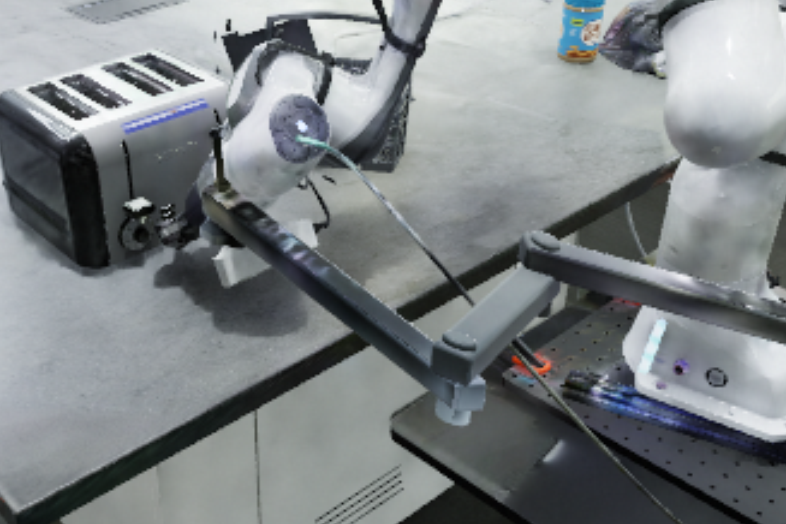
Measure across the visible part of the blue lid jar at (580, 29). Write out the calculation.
Real span: about 9.9 cm
Edges: (576, 62), (583, 7)
Span in pixels = sqrt((583 - 576)^2 + (62 - 7)^2) = 55 px
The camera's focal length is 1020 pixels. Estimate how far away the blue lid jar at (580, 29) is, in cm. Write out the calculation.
Distance = focal length * real span / span in pixels = 1020 * 9.9 / 55 = 183.6 cm
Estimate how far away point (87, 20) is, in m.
2.135
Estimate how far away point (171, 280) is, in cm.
130.8
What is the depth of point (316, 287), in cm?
71.3
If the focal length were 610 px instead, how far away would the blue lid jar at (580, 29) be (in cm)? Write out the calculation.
Distance = focal length * real span / span in pixels = 610 * 9.9 / 55 = 109.8 cm
